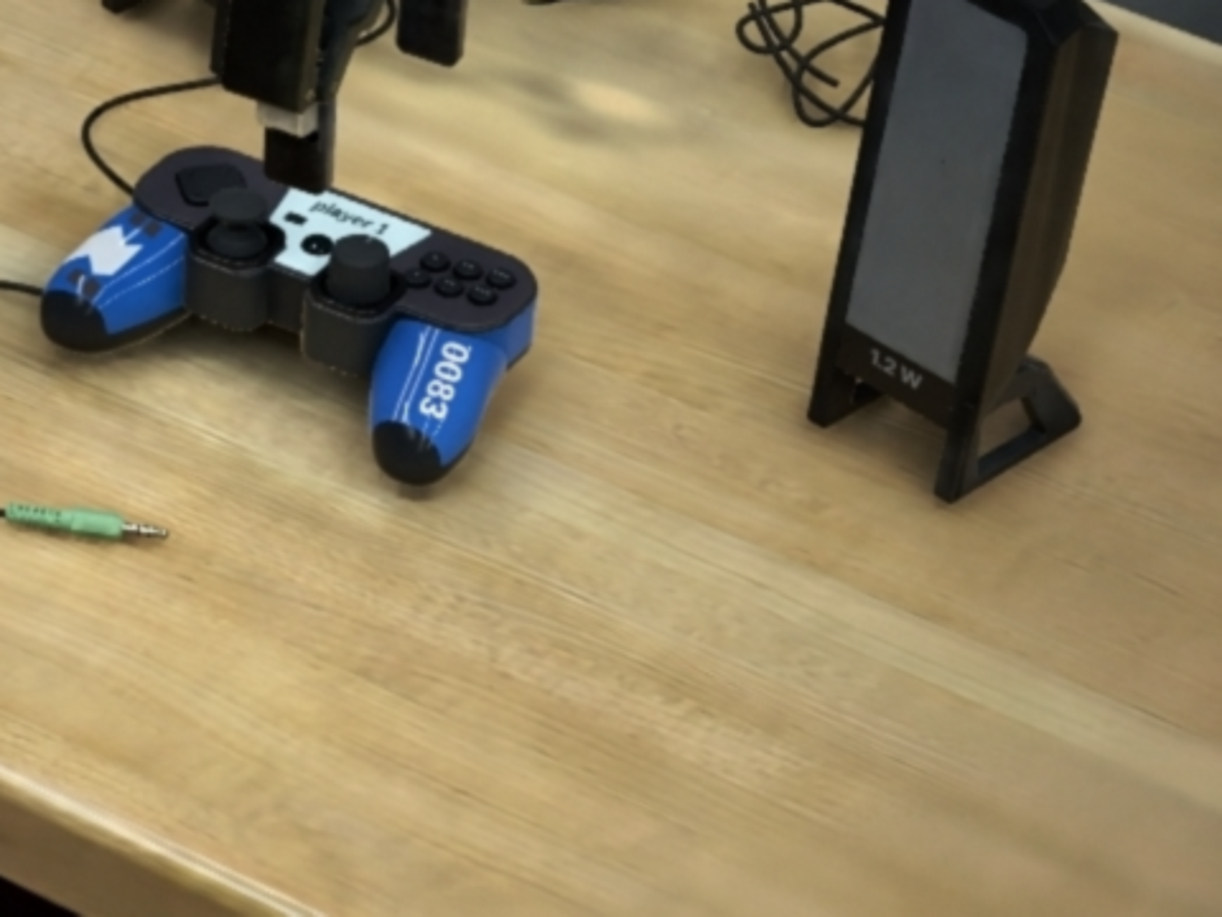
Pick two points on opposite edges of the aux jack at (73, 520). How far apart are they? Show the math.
Actual span ≈ 5.1 cm
Edges: (5, 511), (167, 534)
Span in pixels = sqrt((167 - 5)^2 + (534 - 511)^2) = 164 px
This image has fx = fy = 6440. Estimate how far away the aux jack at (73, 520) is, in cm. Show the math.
Depth = focal length * actual span / span in pixels = 6440 * 5.1 / 164 = 200.3 cm
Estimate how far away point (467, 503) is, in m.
2.021
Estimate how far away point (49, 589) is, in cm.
197.5
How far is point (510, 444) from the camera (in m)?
2.048
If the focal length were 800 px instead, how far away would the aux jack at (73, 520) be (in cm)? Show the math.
Depth = focal length * actual span / span in pixels = 800 * 5.1 / 164 = 24.9 cm
